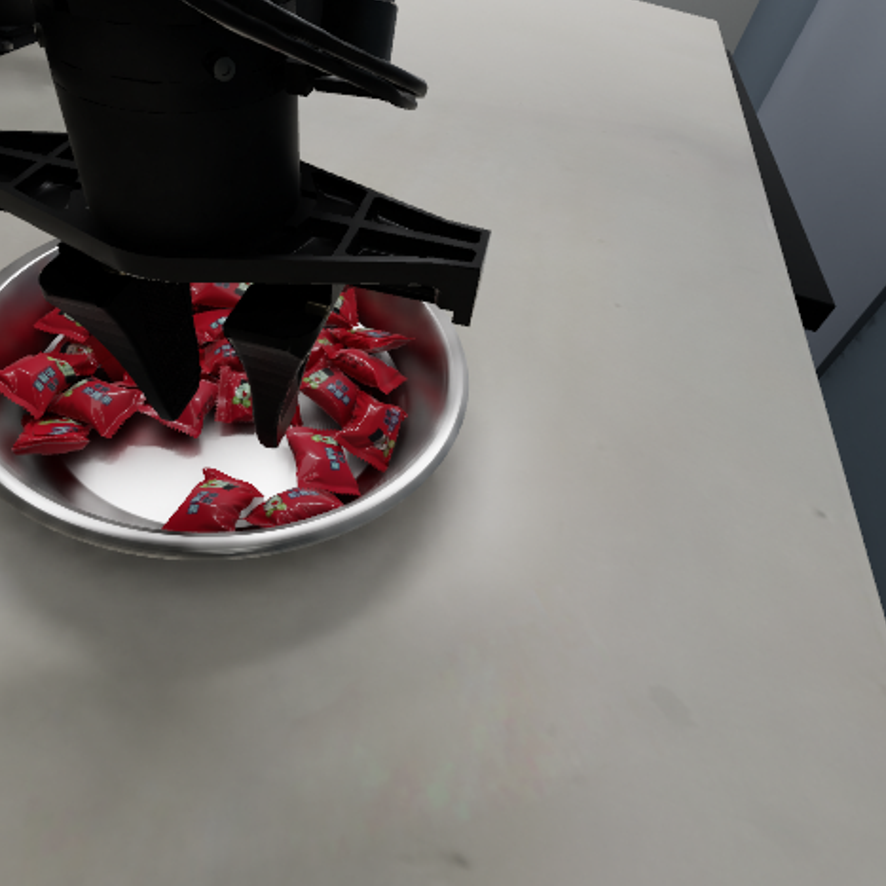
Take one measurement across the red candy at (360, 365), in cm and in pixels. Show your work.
Physical span: about 4.4 cm
Opposite edges: (322, 346), (399, 384)
Span in the image = sqrt((399 - 322)^2 + (384 - 346)^2) = 86 px
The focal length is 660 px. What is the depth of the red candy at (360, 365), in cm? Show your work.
Distance from the camera = focal length * physical span / span in the image = 660 * 4.4 / 86 = 33.8 cm
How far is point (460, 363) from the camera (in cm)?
33.0
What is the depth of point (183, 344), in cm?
23.7
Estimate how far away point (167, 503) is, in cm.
28.5
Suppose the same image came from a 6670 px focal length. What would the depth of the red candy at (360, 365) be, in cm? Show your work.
Distance from the camera = focal length * physical span / span in the image = 6670 * 4.4 / 86 = 341.3 cm
